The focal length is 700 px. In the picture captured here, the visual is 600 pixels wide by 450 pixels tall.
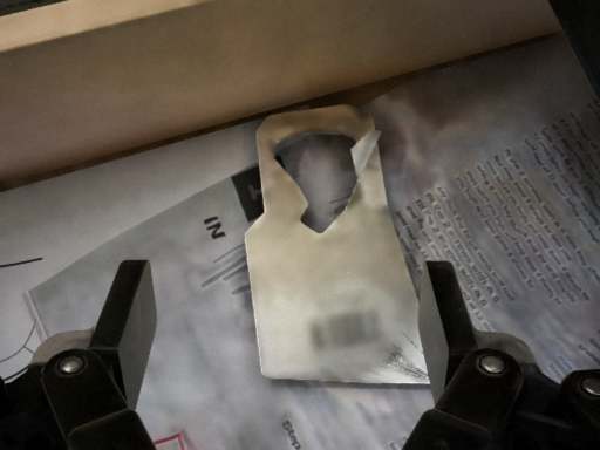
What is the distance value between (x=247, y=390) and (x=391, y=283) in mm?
62

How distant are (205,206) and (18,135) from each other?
0.227 feet

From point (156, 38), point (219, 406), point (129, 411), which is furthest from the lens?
point (219, 406)

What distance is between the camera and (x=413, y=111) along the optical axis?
27.9 centimetres

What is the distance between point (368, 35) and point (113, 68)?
9.0 centimetres

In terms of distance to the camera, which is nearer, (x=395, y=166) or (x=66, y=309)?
(x=66, y=309)

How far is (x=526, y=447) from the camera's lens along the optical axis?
0.454 ft

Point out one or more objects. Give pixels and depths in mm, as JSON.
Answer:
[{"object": "flat silvery sheet", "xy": [311, 321], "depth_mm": 241}]

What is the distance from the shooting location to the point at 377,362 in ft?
0.778

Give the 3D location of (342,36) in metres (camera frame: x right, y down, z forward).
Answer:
(0.015, -0.065, 0.244)

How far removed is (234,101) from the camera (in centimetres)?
26.2

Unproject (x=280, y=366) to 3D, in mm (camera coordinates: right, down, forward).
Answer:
(-6, 47, 235)

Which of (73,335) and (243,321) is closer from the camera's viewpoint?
(73,335)

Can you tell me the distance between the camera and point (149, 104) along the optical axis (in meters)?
0.244

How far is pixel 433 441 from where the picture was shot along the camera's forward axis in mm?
116

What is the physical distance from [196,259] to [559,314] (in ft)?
0.431

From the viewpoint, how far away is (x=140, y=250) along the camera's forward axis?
0.840 ft

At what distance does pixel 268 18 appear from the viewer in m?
0.218
